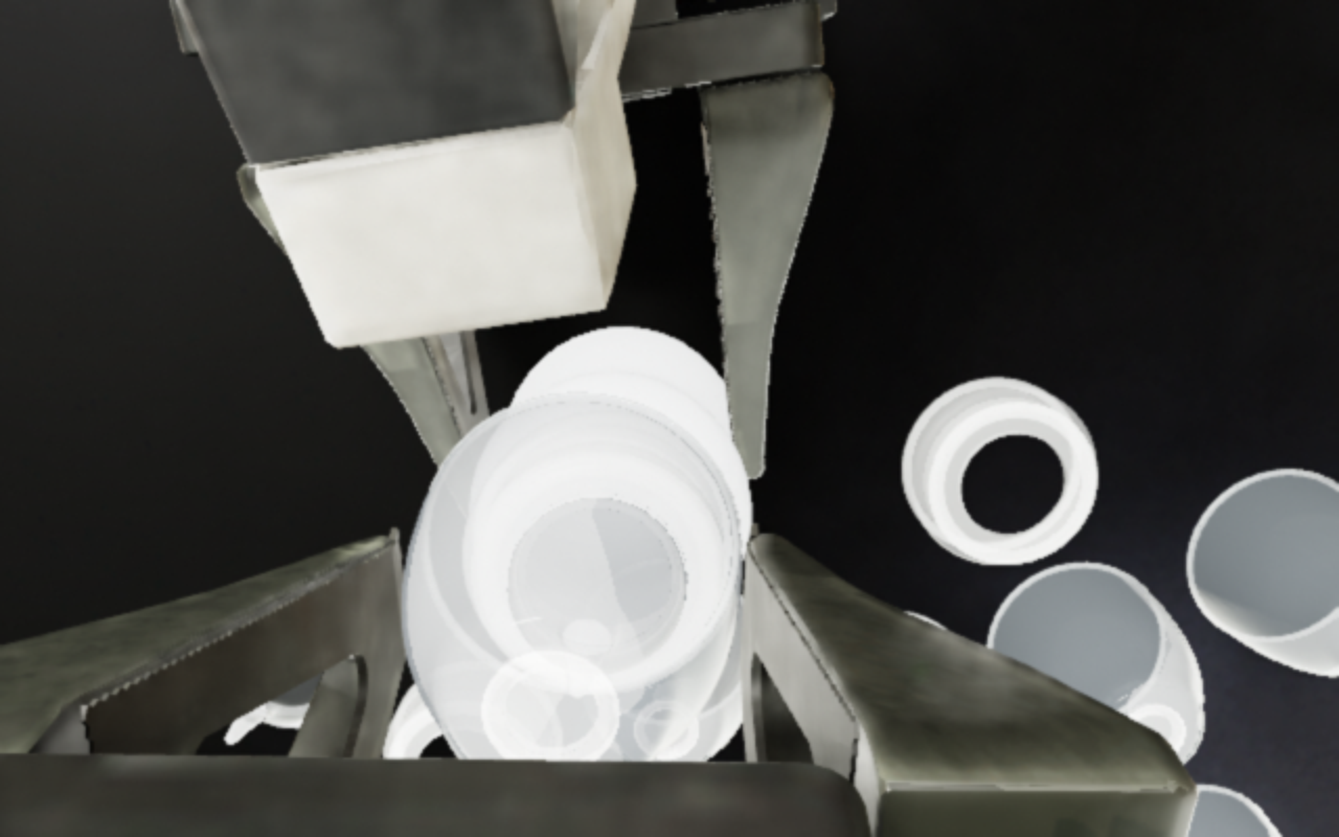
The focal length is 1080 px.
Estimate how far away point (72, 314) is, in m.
0.258
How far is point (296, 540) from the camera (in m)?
0.269
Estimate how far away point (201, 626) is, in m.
0.090
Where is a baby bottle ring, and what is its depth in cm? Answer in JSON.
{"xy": [1001, 406], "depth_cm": 24.4}
